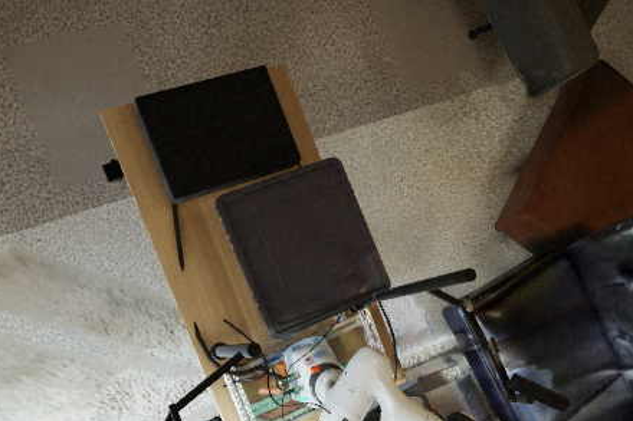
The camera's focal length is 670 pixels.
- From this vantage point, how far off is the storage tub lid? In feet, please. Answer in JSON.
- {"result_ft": 6.6}
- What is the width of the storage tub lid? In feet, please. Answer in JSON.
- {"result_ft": 1.4}
